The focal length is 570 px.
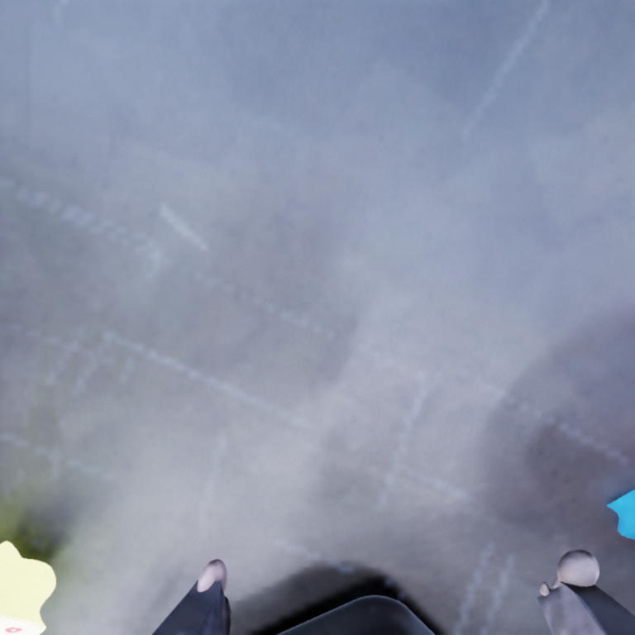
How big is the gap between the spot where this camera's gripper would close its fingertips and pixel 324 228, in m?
0.093

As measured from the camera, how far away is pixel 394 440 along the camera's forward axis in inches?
7.84

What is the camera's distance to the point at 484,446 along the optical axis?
0.657ft

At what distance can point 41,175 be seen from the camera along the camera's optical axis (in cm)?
15.6

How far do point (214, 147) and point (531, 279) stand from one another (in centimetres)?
9.8

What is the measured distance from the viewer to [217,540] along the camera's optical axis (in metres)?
0.224

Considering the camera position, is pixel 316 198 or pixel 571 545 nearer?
pixel 316 198

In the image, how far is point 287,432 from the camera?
0.198 metres

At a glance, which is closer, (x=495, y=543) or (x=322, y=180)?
(x=322, y=180)

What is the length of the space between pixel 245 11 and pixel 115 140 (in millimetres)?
47

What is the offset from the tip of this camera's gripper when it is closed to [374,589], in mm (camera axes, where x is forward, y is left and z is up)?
(124, -10, -61)

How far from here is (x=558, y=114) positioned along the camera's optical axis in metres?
0.147

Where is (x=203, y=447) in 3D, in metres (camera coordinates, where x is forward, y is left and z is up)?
(0.202, 0.040, -0.046)

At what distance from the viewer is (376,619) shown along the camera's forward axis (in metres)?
0.211

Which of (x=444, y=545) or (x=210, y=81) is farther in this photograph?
(x=444, y=545)

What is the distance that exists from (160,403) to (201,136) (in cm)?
9.0

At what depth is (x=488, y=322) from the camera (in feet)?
0.579

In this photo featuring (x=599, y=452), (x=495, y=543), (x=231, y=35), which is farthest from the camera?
(x=495, y=543)

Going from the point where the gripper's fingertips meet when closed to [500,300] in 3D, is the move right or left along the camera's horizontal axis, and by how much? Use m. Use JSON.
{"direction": "right", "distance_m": 0.042}

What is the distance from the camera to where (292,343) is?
181 millimetres

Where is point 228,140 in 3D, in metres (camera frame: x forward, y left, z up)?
(0.151, 0.023, 0.047)

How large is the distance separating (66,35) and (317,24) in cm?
6.1

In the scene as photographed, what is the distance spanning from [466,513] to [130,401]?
13.0 centimetres

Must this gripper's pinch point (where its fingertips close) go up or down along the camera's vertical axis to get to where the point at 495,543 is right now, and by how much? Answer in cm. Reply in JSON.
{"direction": "down", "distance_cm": 3.6}

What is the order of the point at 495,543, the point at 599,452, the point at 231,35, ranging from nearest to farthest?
the point at 231,35 < the point at 599,452 < the point at 495,543

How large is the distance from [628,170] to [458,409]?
0.088 metres

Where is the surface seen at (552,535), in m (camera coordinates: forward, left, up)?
(0.221, -0.091, -0.085)
